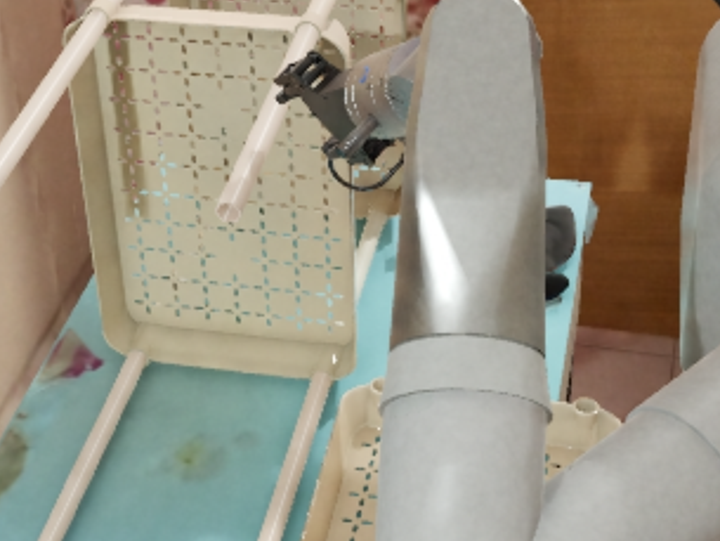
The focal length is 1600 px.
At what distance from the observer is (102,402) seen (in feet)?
5.123

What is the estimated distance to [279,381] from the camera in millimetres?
1583

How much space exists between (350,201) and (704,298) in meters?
0.428

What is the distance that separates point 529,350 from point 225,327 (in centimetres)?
78.4

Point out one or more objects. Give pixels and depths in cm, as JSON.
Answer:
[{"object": "white frame rod", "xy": [227, 204], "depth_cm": 115.6}]

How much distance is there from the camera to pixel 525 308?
85.6 cm

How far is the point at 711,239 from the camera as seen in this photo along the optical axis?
1061 mm

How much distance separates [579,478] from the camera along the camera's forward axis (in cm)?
85.4

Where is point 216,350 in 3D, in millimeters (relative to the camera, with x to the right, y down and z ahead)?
(-143, 80, 1592)

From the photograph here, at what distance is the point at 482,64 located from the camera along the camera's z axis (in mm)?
880

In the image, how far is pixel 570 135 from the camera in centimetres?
261.5

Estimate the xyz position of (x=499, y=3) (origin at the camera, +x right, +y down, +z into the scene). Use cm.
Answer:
(7.8, -14.9, 89.4)

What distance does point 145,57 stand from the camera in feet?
4.713

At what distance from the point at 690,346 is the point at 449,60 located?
13.56 inches

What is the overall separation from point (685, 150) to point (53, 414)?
1.361 meters
